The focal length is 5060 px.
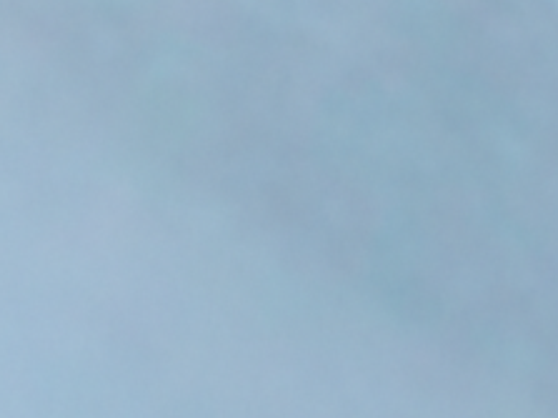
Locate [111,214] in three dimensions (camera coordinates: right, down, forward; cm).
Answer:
(-2.9, 0.1, 87.8)

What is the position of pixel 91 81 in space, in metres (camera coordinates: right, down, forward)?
(-0.032, -0.022, 0.875)

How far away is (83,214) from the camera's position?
0.88 meters

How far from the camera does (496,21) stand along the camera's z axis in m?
0.91

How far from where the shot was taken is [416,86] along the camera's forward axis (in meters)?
0.90

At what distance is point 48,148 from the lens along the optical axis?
2.863 ft

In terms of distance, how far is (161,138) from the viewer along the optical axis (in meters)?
0.88

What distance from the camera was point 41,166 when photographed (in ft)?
2.86

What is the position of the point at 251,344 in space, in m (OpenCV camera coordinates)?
(-0.005, 0.024, 0.891)

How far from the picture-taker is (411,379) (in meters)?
0.91

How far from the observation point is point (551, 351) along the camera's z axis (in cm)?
91.9

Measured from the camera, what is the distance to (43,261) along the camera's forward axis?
0.87 metres
